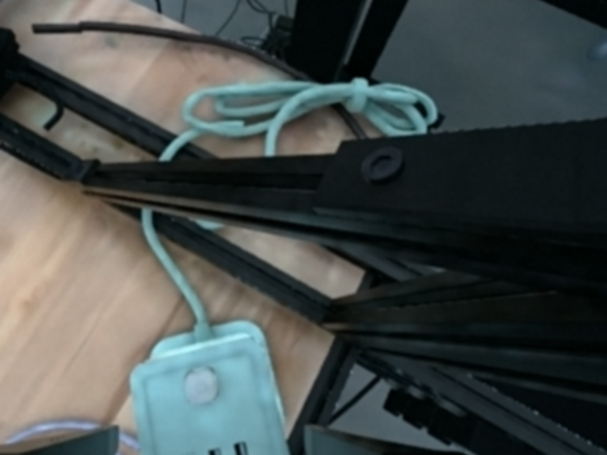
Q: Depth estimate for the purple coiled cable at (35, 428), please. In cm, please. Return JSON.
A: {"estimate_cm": 20.5}
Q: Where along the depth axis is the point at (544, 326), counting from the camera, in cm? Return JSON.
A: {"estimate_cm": 8.2}
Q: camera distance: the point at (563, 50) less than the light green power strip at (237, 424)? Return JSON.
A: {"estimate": false}
